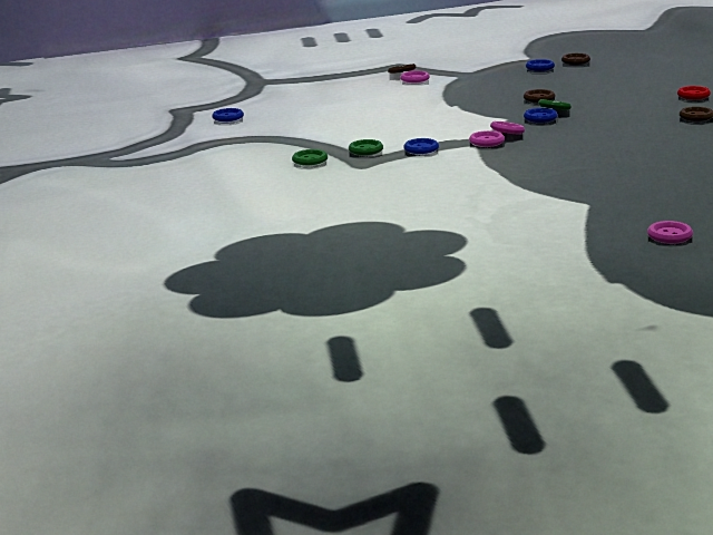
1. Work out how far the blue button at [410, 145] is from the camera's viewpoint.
39.3 centimeters
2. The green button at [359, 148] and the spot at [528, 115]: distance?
6.4 centimeters
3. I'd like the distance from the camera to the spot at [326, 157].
38.9 centimeters
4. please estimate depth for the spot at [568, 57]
49.3 centimeters
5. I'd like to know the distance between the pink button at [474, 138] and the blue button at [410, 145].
2.1 centimeters
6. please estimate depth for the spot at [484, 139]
39.5 centimeters
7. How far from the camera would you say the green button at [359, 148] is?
39.3 centimeters
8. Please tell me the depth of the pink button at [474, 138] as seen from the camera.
39.7 centimeters
